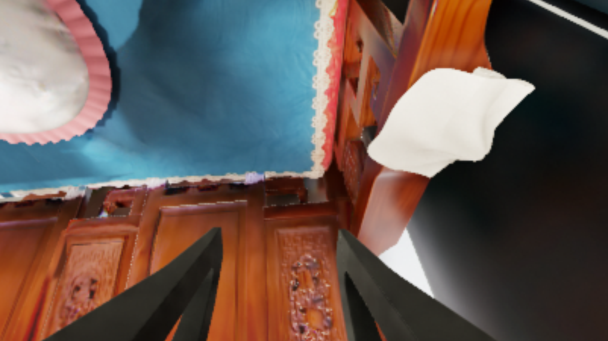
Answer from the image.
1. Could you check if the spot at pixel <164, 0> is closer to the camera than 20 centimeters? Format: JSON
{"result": false}
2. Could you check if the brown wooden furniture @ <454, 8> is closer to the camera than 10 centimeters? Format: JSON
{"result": false}
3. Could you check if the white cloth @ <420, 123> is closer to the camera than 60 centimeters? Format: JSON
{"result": true}
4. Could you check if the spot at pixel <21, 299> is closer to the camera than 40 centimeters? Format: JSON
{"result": false}
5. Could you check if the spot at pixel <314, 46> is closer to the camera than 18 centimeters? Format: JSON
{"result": false}
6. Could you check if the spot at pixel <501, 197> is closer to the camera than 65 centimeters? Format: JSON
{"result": true}
